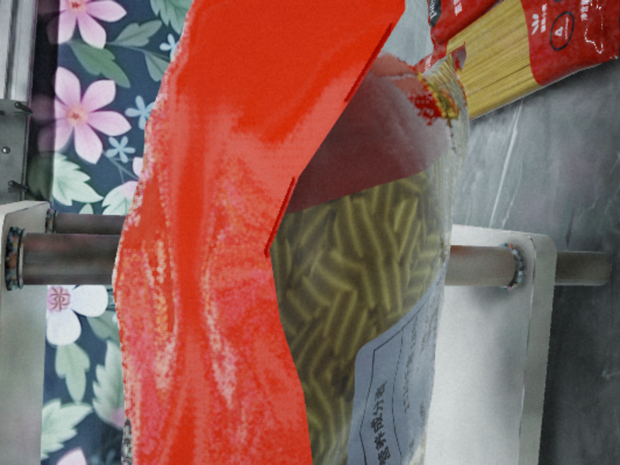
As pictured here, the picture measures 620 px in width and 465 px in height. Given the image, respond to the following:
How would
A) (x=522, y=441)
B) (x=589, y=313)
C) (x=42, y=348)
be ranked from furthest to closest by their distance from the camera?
(x=42, y=348), (x=589, y=313), (x=522, y=441)

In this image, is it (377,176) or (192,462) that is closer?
(192,462)

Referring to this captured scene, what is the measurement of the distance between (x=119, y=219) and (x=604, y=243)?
0.326 meters

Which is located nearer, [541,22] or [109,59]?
[541,22]

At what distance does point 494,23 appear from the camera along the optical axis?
1.536ft

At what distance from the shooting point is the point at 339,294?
0.088 meters

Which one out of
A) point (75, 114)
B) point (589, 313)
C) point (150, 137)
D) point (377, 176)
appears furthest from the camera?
point (75, 114)

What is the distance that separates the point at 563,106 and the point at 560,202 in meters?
0.068

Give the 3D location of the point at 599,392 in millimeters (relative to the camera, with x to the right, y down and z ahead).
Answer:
(183, 101, 379)

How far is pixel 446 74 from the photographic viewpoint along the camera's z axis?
0.199m

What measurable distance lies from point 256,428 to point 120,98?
665 millimetres

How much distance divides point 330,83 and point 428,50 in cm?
60.8

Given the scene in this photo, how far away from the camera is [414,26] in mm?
646

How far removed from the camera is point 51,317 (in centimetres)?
61.1

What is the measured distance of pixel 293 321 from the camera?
0.264ft

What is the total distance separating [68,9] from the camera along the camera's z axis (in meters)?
0.667

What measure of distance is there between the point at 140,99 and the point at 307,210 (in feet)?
2.110

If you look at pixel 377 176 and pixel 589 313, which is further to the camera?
pixel 589 313

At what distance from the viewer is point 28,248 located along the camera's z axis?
0.271 metres

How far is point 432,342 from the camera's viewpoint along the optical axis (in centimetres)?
13.2

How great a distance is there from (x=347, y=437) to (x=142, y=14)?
0.684m

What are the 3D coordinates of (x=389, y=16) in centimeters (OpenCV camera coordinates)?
(0.5, -1.4, 3.9)

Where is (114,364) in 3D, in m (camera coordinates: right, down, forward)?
(-0.196, 0.132, 0.622)
